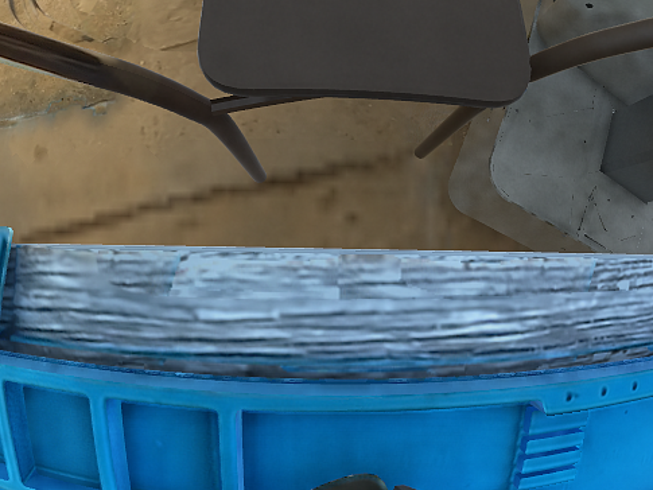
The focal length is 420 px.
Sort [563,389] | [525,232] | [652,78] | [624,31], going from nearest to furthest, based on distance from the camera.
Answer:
[563,389]
[624,31]
[652,78]
[525,232]

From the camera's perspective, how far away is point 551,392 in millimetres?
113

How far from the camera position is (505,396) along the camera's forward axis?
11.2 cm

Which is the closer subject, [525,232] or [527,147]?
[527,147]

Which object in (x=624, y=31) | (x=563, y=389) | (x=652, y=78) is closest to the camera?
(x=563, y=389)

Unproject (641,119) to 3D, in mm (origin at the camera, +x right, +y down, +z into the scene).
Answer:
(471, -187, 492)

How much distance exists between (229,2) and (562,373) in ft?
1.344

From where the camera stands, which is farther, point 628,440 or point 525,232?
point 525,232

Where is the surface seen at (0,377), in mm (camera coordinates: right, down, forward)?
(-107, 44, 106)

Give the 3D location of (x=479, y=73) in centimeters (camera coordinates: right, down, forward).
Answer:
(15.0, -16.6, 37.1)

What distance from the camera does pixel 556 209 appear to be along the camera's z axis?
56.9cm

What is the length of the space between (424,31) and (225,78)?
197mm

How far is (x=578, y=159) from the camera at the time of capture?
57.2cm

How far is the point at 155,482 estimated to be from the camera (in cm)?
11.7

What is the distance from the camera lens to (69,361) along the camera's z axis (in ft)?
0.389

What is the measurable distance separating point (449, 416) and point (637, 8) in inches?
24.70

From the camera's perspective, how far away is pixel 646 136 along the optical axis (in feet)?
1.541

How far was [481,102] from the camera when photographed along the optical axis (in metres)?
0.376

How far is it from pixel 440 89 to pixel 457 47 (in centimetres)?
5.2

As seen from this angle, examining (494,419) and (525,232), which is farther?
(525,232)

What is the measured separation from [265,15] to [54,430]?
38.0 centimetres

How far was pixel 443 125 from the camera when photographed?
626mm

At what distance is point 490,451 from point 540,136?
0.570 meters
